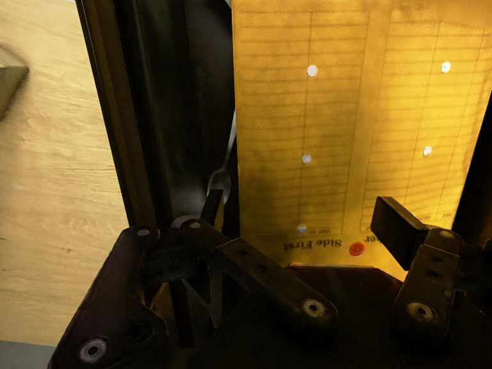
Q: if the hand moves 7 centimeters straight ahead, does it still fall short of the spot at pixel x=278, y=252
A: yes
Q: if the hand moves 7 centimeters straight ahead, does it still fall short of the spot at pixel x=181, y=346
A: no
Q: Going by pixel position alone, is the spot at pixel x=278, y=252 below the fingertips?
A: yes
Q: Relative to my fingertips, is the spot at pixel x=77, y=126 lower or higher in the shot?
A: higher
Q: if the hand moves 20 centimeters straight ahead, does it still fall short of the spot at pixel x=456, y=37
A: no
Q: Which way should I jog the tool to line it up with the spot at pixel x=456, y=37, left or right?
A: right
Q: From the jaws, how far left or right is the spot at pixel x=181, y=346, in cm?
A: 9.0 centimeters to the left
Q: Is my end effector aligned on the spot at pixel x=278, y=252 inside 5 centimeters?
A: no
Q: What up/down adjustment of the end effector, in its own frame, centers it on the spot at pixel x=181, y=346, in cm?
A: 16.7 centimeters down
